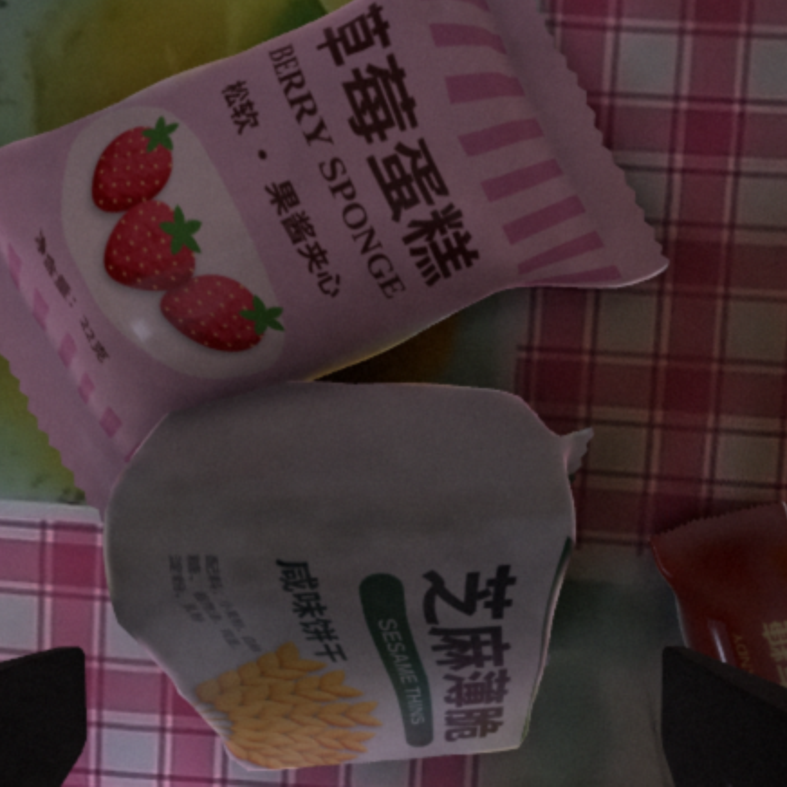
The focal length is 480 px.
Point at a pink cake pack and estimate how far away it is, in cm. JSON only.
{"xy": [434, 111], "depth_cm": 6.4}
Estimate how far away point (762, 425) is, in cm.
10.1
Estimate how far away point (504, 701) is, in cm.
7.4
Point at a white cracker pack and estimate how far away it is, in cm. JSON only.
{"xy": [412, 508], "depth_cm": 5.1}
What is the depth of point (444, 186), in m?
0.07
